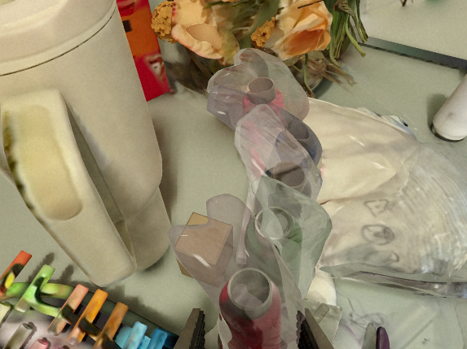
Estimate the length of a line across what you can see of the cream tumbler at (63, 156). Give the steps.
Physical span ≈ 12.7 cm
Edges: (28, 67), (114, 283)
Span in pixels = √((114 − 28)² + (283 − 67)²) = 232 px
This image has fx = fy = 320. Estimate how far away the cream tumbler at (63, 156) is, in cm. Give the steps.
Depth = focal length × physical span / span in pixels = 320 × 12.7 / 232 = 17.5 cm
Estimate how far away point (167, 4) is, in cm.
39.9
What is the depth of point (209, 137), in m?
0.467
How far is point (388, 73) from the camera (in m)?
0.562
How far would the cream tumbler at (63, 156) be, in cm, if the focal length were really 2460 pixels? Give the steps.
Depth = focal length × physical span / span in pixels = 2460 × 12.7 / 232 = 134.7 cm
